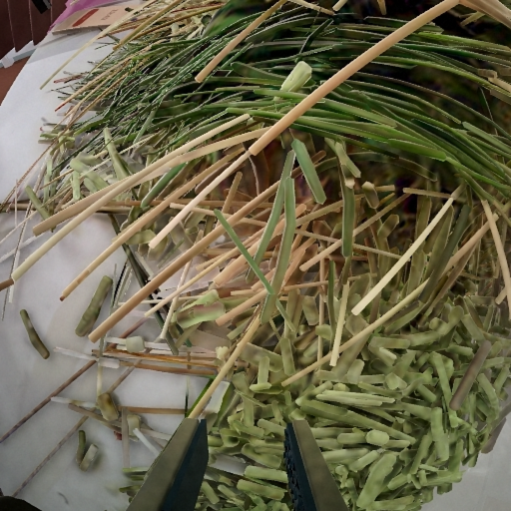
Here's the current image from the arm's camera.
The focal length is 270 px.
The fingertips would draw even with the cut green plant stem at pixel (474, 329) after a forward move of 3.5 centimeters.
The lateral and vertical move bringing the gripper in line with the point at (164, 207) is 4.0 centimeters to the left and 10.1 centimeters up.
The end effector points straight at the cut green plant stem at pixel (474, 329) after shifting 14.6 centimeters to the right and 3.0 centimeters up.
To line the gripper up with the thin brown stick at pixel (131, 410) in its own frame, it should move 8.1 centimeters to the left and 2.4 centimeters down.
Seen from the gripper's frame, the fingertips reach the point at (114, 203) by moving 9.2 centimeters to the left, 11.8 centimeters up and 5.9 centimeters forward.
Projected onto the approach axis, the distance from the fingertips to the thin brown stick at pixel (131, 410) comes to 6.1 centimeters.
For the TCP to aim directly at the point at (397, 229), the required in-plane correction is 10.2 centimeters to the right and 10.1 centimeters up.
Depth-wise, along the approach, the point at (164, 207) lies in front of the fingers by 2.2 centimeters.
